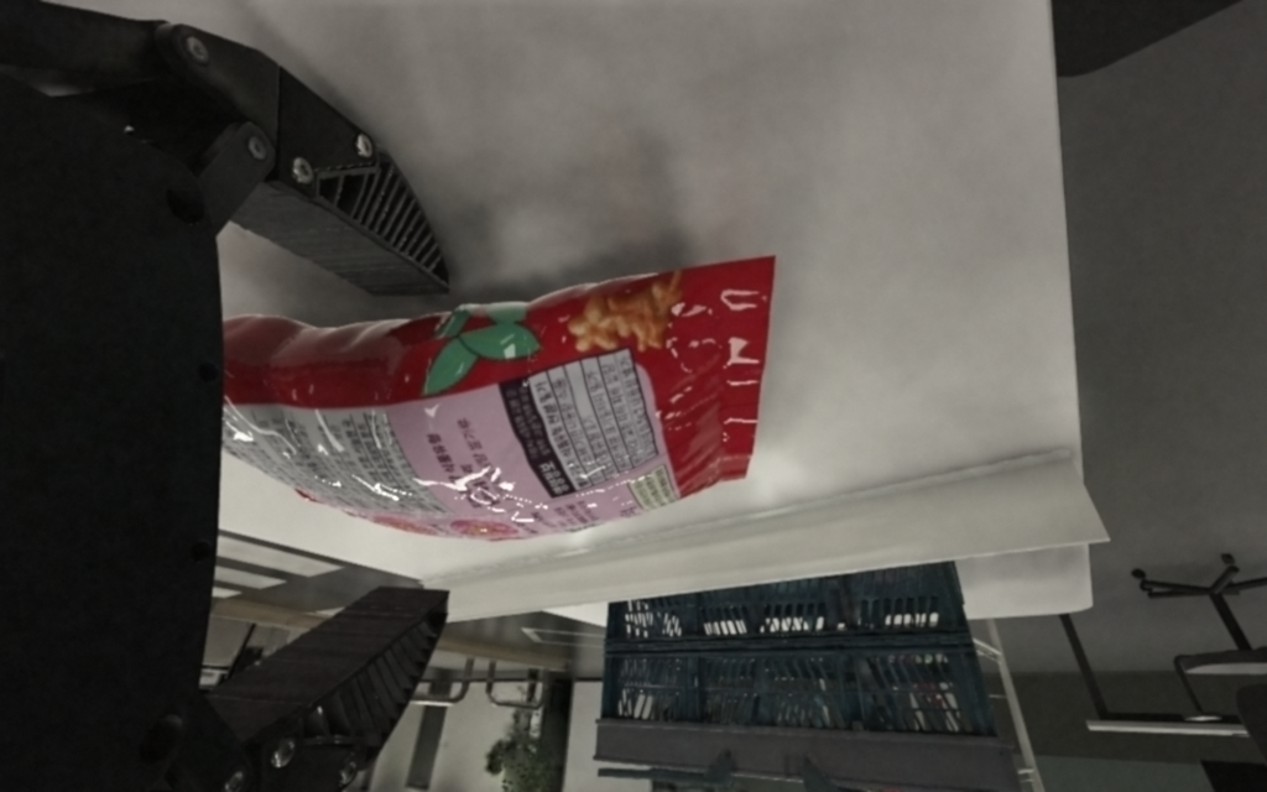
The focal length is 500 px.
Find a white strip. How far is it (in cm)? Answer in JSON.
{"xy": [876, 537], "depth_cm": 30.3}
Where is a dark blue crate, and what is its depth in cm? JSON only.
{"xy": [837, 760], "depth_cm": 33.4}
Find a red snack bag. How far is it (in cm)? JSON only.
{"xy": [642, 396], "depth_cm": 14.6}
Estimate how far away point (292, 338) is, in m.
0.16
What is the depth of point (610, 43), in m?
0.12
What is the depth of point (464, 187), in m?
0.15
